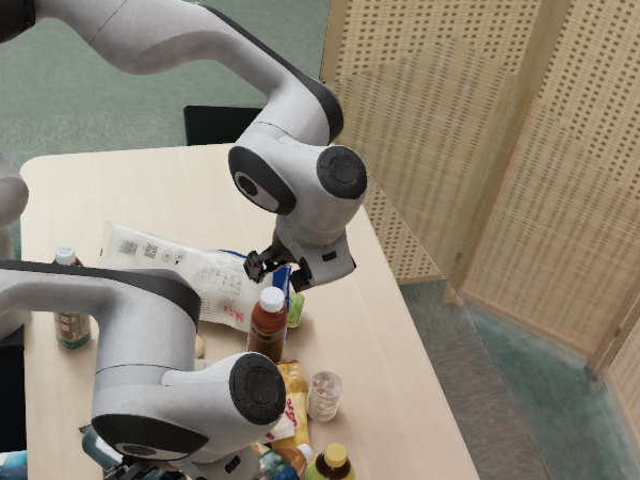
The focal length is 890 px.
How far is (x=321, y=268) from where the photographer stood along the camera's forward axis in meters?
1.19

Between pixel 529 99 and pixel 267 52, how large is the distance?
1.21m

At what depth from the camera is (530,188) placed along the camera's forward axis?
234.5cm

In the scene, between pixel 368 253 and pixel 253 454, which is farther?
pixel 368 253

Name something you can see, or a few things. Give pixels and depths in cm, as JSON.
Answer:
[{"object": "brown bottle", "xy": [267, 341], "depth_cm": 146.6}, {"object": "clear cup", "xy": [317, 404], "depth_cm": 144.4}]

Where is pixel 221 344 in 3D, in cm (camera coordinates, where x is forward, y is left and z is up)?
(156.7, 17.5, -18.4)

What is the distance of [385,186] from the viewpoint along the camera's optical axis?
233.7cm

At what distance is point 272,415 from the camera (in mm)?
835

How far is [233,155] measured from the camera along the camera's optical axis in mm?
1120

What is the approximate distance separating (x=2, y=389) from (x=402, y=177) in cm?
116.6

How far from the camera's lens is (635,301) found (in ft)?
7.63

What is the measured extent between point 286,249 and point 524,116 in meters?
1.20

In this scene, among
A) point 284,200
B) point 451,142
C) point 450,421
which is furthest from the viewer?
point 451,142

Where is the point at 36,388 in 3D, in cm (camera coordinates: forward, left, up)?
(145.1, 46.7, -24.6)

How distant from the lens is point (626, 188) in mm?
2170

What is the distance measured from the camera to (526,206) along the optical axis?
2384 millimetres

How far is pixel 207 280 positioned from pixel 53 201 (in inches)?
17.12

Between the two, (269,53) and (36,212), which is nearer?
(269,53)
